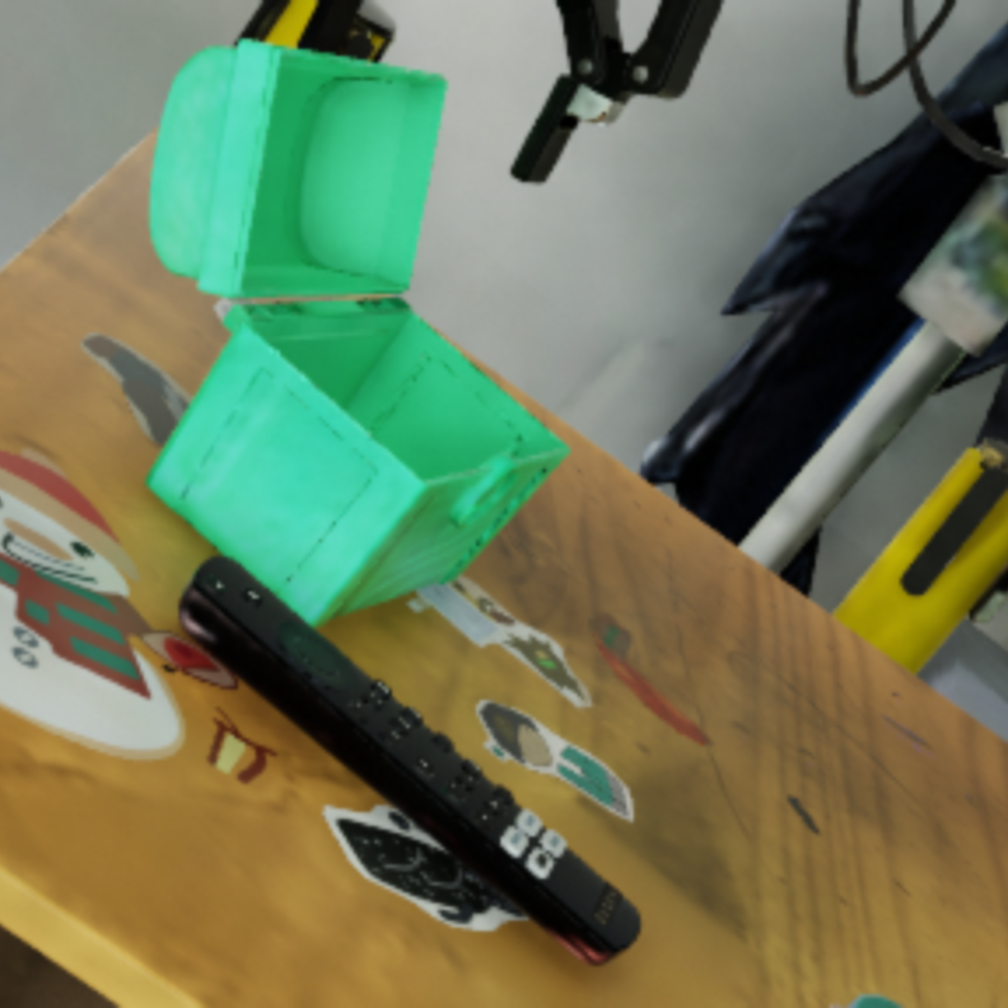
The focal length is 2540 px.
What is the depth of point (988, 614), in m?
1.486
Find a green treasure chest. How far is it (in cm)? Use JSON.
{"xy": [323, 505], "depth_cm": 74.4}
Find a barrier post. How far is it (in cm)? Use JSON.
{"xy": [985, 540], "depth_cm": 147.3}
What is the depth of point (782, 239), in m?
2.769
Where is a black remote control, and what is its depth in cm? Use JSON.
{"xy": [579, 922], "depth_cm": 67.5}
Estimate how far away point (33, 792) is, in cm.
58.2
